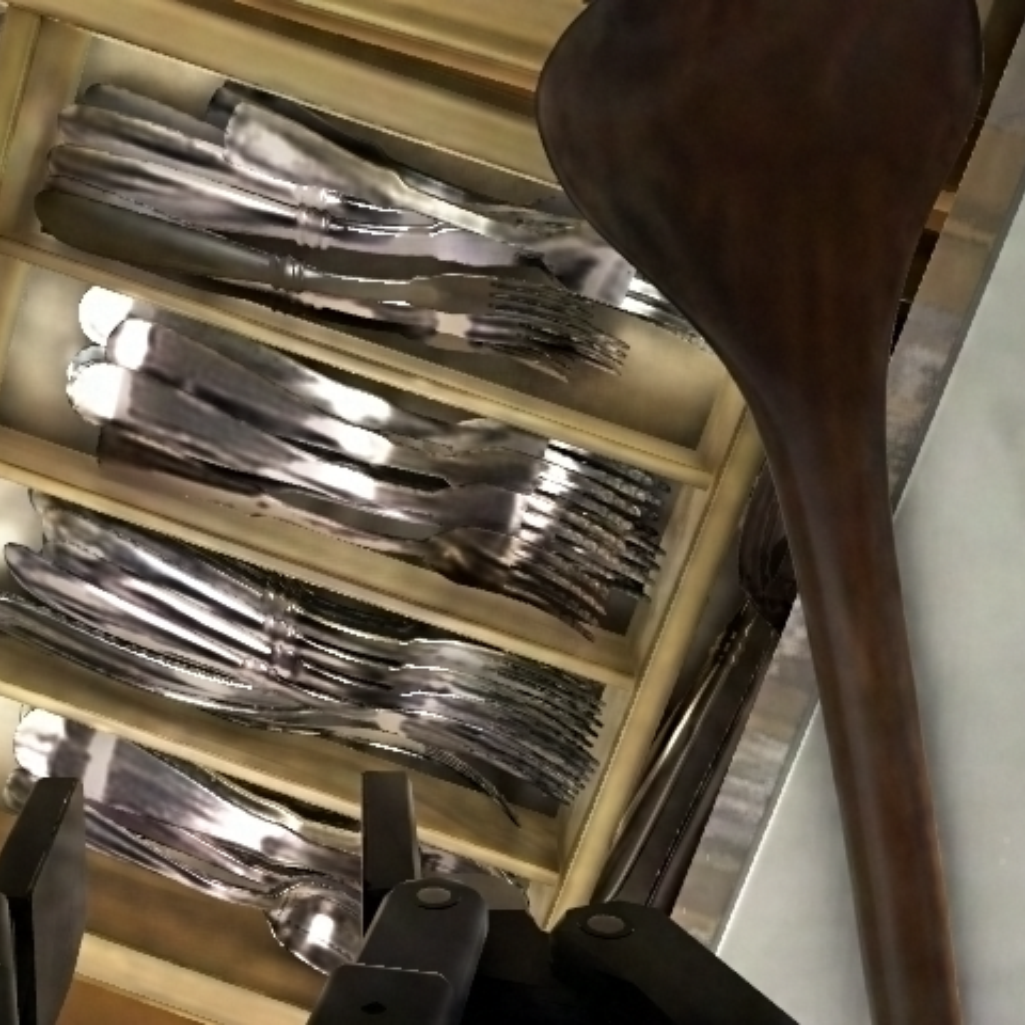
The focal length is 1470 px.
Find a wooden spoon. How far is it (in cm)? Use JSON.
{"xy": [737, 137], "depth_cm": 25.9}
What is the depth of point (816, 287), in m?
0.26
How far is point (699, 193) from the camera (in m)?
0.26
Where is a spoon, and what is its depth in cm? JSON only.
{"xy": [300, 929], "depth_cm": 48.5}
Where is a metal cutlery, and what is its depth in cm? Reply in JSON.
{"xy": [56, 206], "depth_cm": 45.1}
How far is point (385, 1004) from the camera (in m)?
0.14
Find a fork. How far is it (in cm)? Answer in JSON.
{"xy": [502, 511], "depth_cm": 45.6}
